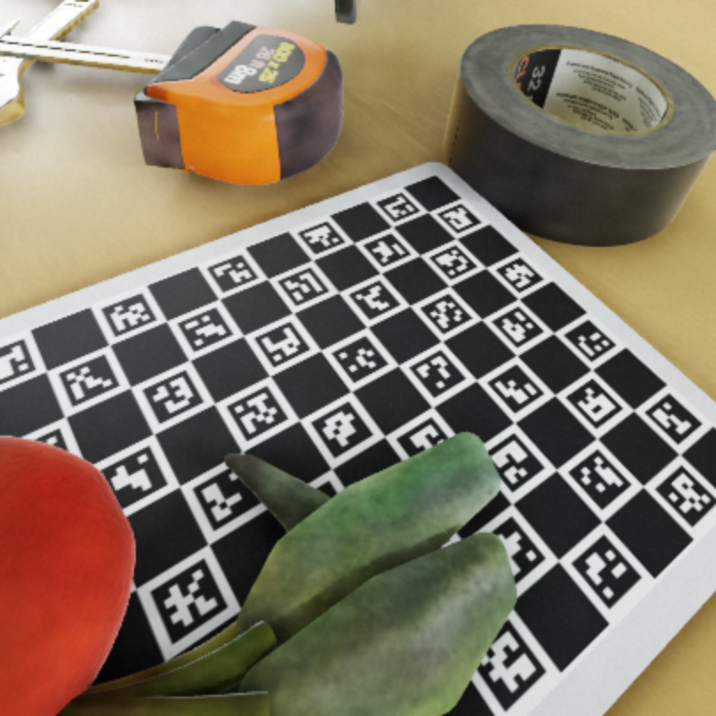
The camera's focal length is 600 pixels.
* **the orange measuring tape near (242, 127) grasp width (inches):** 3.3
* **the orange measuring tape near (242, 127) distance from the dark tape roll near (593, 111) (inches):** 7.6
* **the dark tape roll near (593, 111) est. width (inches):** 4.5
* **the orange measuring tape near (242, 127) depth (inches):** 9.5
